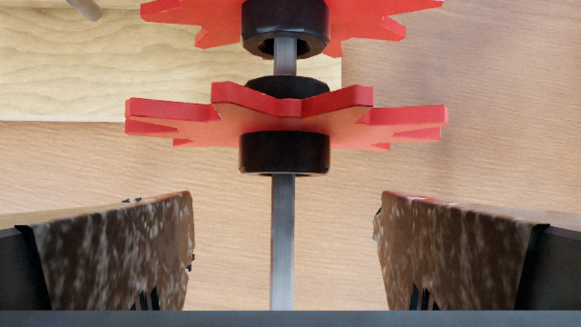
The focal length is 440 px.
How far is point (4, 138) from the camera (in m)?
0.188
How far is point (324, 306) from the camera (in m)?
0.182
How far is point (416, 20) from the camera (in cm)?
19.3
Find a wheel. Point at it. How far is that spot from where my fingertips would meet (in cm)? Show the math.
Where the fingertips would meet: pixel (287, 214), depth ≈ 10.4 cm
Wheel: pixel (280, 130), depth ≈ 10.5 cm
Forward = object depth - fingertip depth = 10.5 - 10.4 = 0.1 cm
Right of the fingertips ≈ -0.2 cm
Down from the fingertips ≈ -2.0 cm
Distance = sqrt(forward^2 + right^2 + down^2) = sqrt(0.1^2 + (-0.2)^2 + (-2.0)^2) = 2.0 cm
